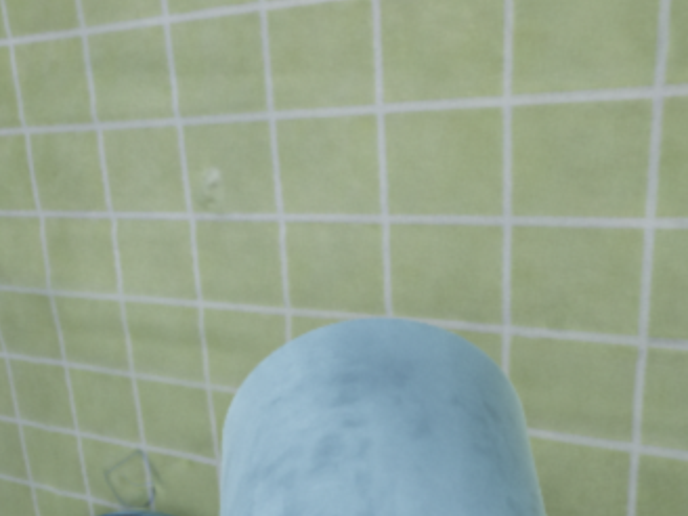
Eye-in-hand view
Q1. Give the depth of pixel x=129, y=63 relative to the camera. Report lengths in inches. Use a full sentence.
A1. Pixel x=129, y=63 sits 12.7 in from the camera.

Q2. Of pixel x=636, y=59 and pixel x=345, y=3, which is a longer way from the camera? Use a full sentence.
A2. Of the two, pixel x=636, y=59 and pixel x=345, y=3, the farther is pixel x=345, y=3.

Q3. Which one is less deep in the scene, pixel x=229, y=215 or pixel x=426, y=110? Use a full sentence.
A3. Weighing pixel x=229, y=215 against pixel x=426, y=110 for camera distance, the nearer is pixel x=426, y=110.

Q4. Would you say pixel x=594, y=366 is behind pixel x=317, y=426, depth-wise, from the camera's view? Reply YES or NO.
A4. YES

